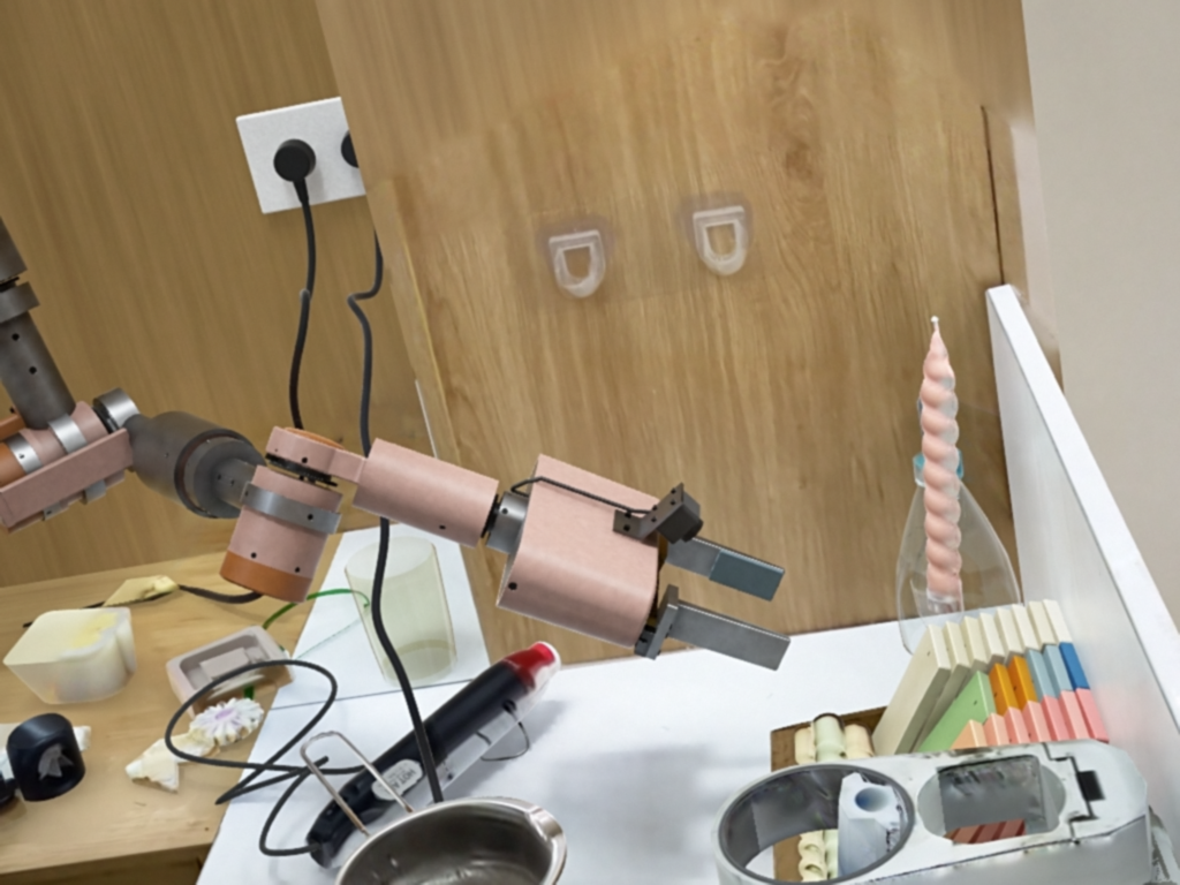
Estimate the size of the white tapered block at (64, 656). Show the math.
Real span ≈ 10.5 cm
Endpoints: (3, 662), (134, 651)
Apparent span = √((134 − 3)² + (662 − 651)²) = 131 px
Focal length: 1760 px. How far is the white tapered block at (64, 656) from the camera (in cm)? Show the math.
Depth = focal length × real span ÷ apparent span = 1760 × 10.5 ÷ 131 = 141.1 cm
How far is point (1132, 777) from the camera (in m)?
0.73
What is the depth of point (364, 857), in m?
0.94
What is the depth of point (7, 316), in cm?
125.4
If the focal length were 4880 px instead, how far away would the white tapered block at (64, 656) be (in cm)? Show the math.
Depth = focal length × real span ÷ apparent span = 4880 × 10.5 ÷ 131 = 391.1 cm
